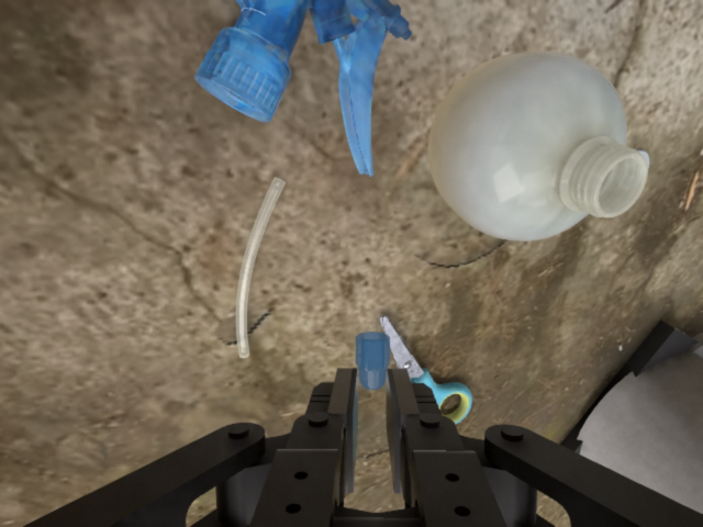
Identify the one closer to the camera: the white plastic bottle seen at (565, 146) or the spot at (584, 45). The white plastic bottle seen at (565, 146)
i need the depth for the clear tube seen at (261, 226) 21 centimeters
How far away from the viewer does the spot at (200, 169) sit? 19 centimeters
